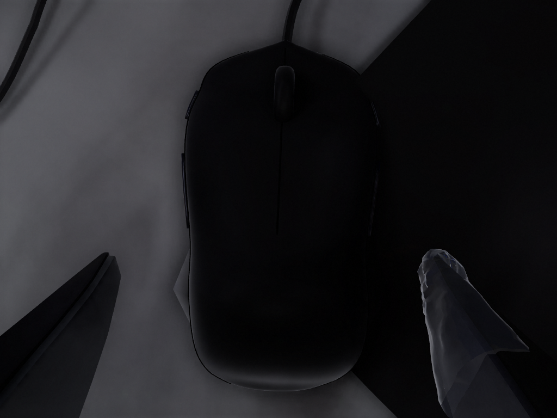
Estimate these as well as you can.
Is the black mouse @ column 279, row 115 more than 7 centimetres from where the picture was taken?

Yep

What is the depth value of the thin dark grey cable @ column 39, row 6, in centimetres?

13.8 centimetres.

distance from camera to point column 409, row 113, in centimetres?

That's 13.1 centimetres.

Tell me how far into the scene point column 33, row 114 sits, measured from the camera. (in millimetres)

147 millimetres from the camera.

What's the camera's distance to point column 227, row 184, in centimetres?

It's roughly 11.3 centimetres from the lens.

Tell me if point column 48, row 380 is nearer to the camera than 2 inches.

Nope

